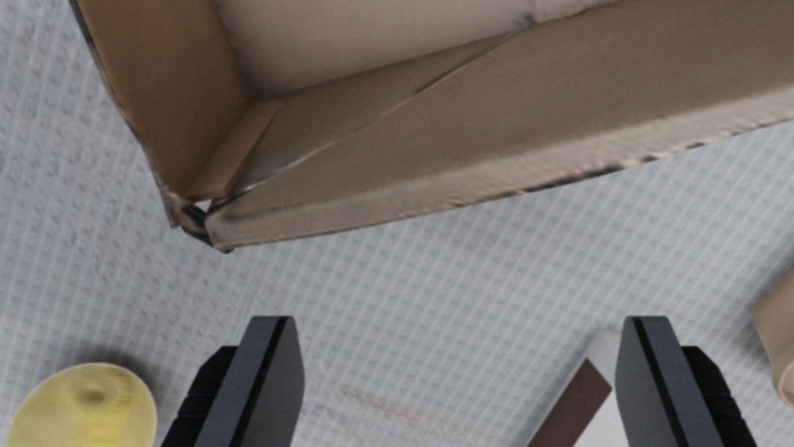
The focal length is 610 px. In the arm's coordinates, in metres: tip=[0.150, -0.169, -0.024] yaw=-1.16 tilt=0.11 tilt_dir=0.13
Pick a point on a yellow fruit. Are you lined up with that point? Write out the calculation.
Yellow fruit: pixel (67, 439)
Spot straight below the gripper: (453, 201)
Offset right in the image ≈ -0.176 m
Offset up in the image ≈ -0.144 m
Image right, in the arm's axes = (cos(yaw), sin(yaw)) = (cos(-1.16), sin(-1.16)) = (0.399, -0.917)
Image up, in the arm's axes = (-sin(yaw), cos(yaw)) = (0.917, 0.399)
Move = offset right · image right + offset up · image up = -0.176 · (0.399, -0.917) + (-0.144) · (0.917, 0.399) = (-0.202, 0.104) m
Goal = tip + move = (0.150, -0.169) + (-0.202, 0.104) = (-0.052, -0.065) m
Distance to move = √((-0.202)² + 0.104²) = 0.227 m
Lined up (within 0.02 m)? 0.227 ≥ 0.02, so no
